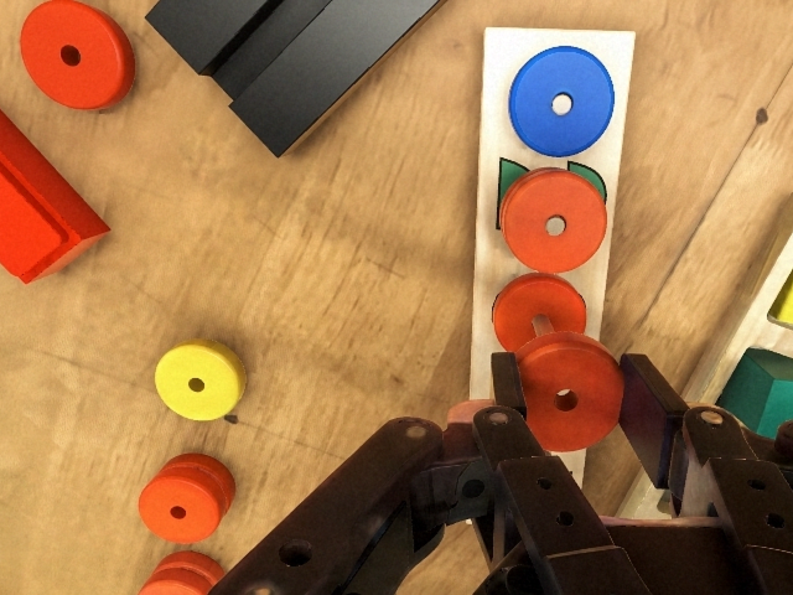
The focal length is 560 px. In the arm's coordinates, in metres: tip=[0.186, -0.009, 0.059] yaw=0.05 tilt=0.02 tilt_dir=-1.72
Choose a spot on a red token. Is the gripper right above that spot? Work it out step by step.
Red token: pixel (195, 508)
Going straight down, the gripper lands at: (546, 339)
Gap right in the picture: about -0.150 m
Gap up in the picture: about -0.093 m
Picture right, in the arm's axes = (cos(yaw), sin(yaw)) = (cos(0.05), sin(0.05)) = (0.999, 0.050)
Picture up, in the arm's axes = (-sin(yaw), cos(yaw)) = (-0.050, 0.999)
Move = gap right * picture right + gap up * picture up = -0.150 * (0.999, 0.050) + (-0.093) * (-0.050, 0.999) = (-0.145, -0.100) m
Target = tip + move = (0.186, -0.009) + (-0.145, -0.100) = (0.041, -0.109) m
Length of the move = sqrt((-0.145)^2 + (-0.100)^2) = 0.176 m
Lined up (within 0.02 m)? 0.176 >= 0.02, so no
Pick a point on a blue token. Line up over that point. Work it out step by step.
Blue token: pixel (532, 115)
Going straight down, the gripper lands at: (546, 339)
Gap right in the picture: about -0.006 m
Gap up in the picture: about 0.076 m
Picture right, in the arm's axes = (cos(yaw), sin(yaw)) = (cos(0.05), sin(0.05)) = (0.999, 0.050)
Picture up, in the arm's axes = (-sin(yaw), cos(yaw)) = (-0.050, 0.999)
Move = gap right * picture right + gap up * picture up = -0.006 * (0.999, 0.050) + 0.076 * (-0.050, 0.999) = (-0.010, 0.076) m
Target = tip + move = (0.186, -0.009) + (-0.010, 0.076) = (0.176, 0.067) m
Length of the move = sqrt((-0.010)^2 + 0.076^2) = 0.077 m
Lined up before moving (within 0.02 m)? 0.077 >= 0.02, so no
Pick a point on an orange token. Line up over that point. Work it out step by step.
Orange token: pixel (527, 246)
Going straight down, the gripper lands at: (546, 339)
Gap right in the picture: about -0.006 m
Gap up in the picture: about 0.032 m
Picture right, in the arm's axes = (cos(yaw), sin(yaw)) = (cos(0.05), sin(0.05)) = (0.999, 0.050)
Picture up, in the arm's axes = (-sin(yaw), cos(yaw)) = (-0.050, 0.999)
Move = gap right * picture right + gap up * picture up = -0.006 * (0.999, 0.050) + 0.032 * (-0.050, 0.999) = (-0.008, 0.032) m
Target = tip + move = (0.186, -0.009) + (-0.008, 0.032) = (0.178, 0.023) m
Length of the move = sqrt((-0.008)^2 + 0.032^2) = 0.033 m
Lined up before moving (within 0.02 m)? 0.033 >= 0.02, so no
